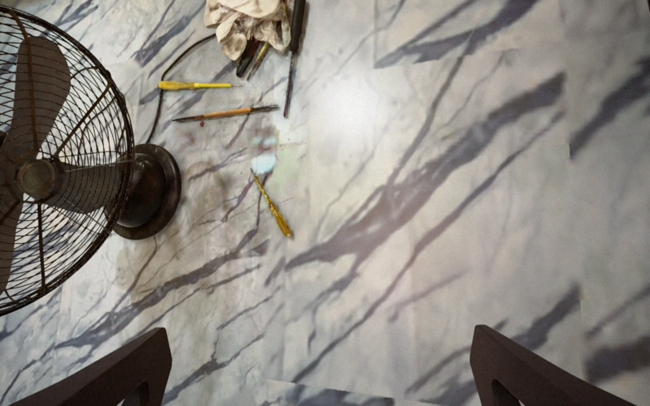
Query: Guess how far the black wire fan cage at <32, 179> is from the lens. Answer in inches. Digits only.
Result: 22.0
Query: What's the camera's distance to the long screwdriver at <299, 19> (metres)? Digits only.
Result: 0.802
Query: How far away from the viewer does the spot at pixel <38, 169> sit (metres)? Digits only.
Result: 0.565
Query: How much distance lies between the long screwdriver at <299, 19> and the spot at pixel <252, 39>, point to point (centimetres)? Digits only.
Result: 12.0
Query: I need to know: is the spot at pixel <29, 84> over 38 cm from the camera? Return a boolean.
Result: true
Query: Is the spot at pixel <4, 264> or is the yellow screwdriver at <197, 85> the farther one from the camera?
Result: yellow screwdriver at <197, 85>
